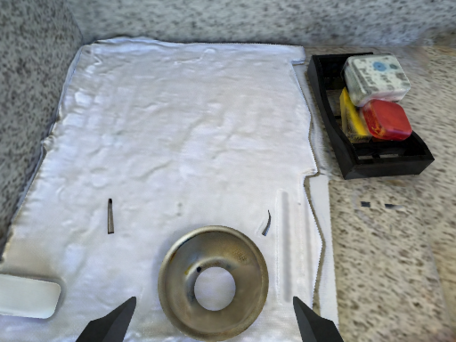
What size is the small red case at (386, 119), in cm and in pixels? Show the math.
Real span ≈ 5.0 cm
Opposite edges: (363, 116), (409, 123)
Span in pixels = √((409 − 363)² + (123 − 116)²) = 47 px
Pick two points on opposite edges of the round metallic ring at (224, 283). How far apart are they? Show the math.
Real span ≈ 8.2 cm
Opposite edges: (157, 283), (268, 283)
Span in pixels = 268 − 157 = 111 px
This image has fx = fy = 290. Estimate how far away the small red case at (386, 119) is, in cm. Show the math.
Distance from the camera = focal length × real span / span in pixels = 290 × 5.0 / 47 = 30.9 cm
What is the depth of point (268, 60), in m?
0.413
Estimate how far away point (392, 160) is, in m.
0.292
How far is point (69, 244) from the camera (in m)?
0.268
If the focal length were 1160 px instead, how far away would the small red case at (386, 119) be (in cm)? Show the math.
Distance from the camera = focal length × real span / span in pixels = 1160 × 5.0 / 47 = 123.4 cm
